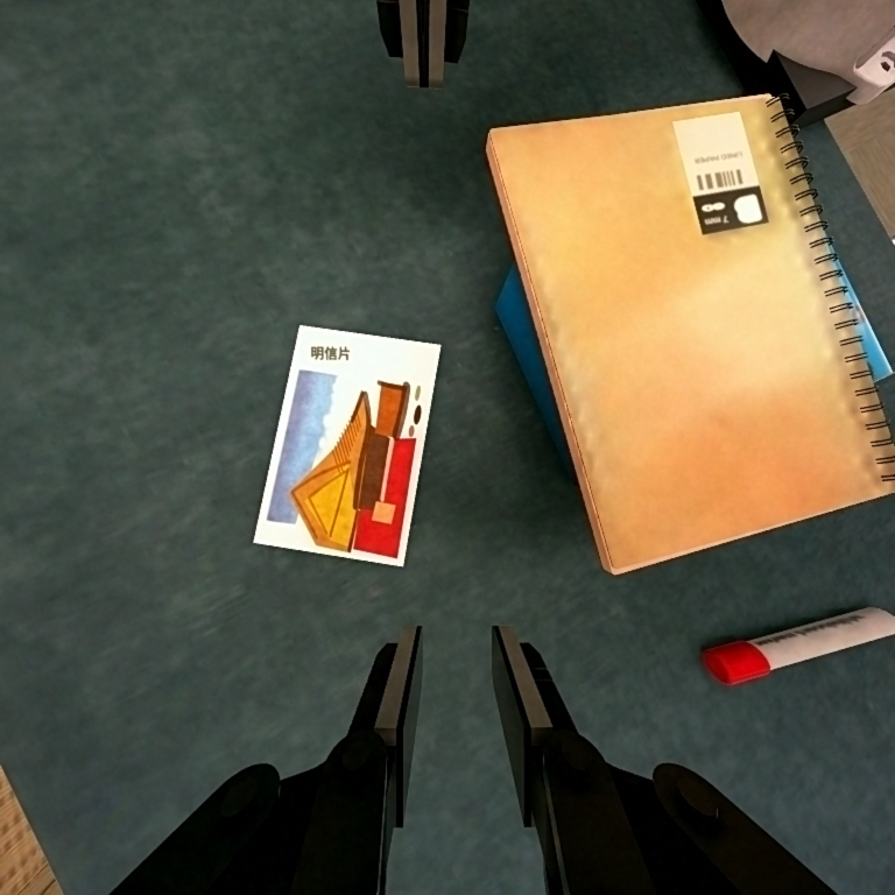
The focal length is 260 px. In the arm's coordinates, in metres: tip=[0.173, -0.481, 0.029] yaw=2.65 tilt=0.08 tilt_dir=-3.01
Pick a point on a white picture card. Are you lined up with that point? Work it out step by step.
White picture card: at (330, 499)
Going straight down, the gripper lands at: (445, 566)
Error right in the picture ≈ -0.074 m
Error up in the picture ≈ 0.045 m
Picture right, in the arm's axes = (cos(yaw), sin(yaw)) = (cos(2.65), sin(2.65)) = (-0.882, 0.472)
Picture up, in the arm's axes = (-sin(yaw), cos(yaw)) = (-0.472, -0.882)
Move = error right × picture right + error up × picture up = -0.074 × (-0.882, 0.472) + 0.045 × (-0.472, -0.882) = (0.044, -0.075) m
Goal = tip + move = (0.173, -0.481) + (0.044, -0.075) = (0.217, -0.556) m
Length of the move = √(0.044² + (-0.075)²) = 0.087 m
Lined up (within 0.02 m)? 0.087 ≥ 0.02, so no
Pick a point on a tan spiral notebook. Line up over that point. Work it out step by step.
Tan spiral notebook: at (742, 307)
Going straight down, the gripper lands at: (445, 566)
Error right in the picture ≈ 0.141 m
Error up in the picture ≈ 0.144 m
Picture right, in the arm's axes = (cos(yaw), sin(yaw)) = (cos(2.65), sin(2.65)) = (-0.882, 0.472)
Picture up, in the arm's axes = (-sin(yaw), cos(yaw)) = (-0.472, -0.882)
Move = error right × picture right + error up × picture up = 0.141 × (-0.882, 0.472) + 0.144 × (-0.472, -0.882) = (-0.192, -0.060) m
Goal = tip + move = (0.173, -0.481) + (-0.192, -0.060) = (-0.019, -0.541) m
Length of the move = √((-0.192)² + (-0.060)²) = 0.201 m
Lined up before moving (within 0.02 m)? 0.201 ≥ 0.02, so no
